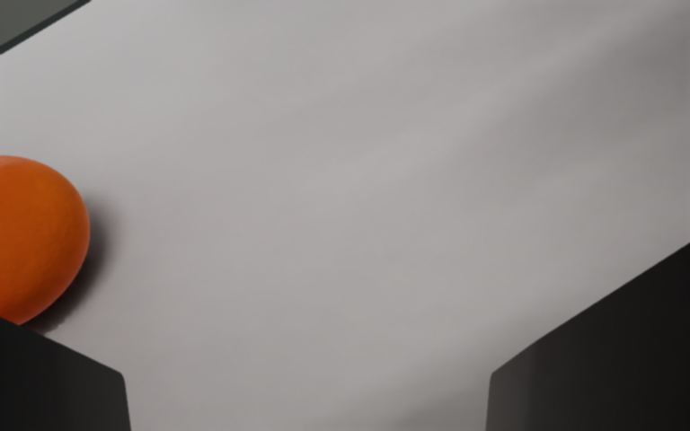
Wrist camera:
Point x=273, y=253 — depth?
[1] 209 mm
[2] 112 mm
1
Work out how far point x=344, y=102 is from the camera's viewpoint.
[1] 148 mm
[2] 90 mm
[3] 245 mm
[4] 54 mm
3
How far from the camera would you say point x=646, y=171 is?
[1] 307 mm
[2] 179 mm
[3] 105 mm
2
What's the z-distance of point x=393, y=187 from the camera?
[1] 447 mm
[2] 209 mm
[3] 98 mm
[4] 956 mm
2
Which is further into the scene, point x=3, y=295 or point x=171, y=206?
[1] point x=171, y=206
[2] point x=3, y=295
1
